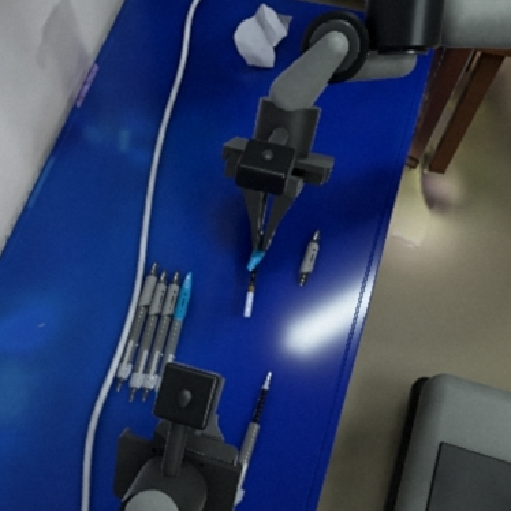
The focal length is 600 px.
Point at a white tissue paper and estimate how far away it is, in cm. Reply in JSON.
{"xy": [247, 40], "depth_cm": 70.6}
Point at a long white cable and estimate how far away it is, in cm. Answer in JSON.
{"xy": [153, 172], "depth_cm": 68.1}
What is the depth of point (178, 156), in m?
0.69
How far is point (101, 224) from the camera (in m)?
0.67
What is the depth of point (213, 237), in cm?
65.4
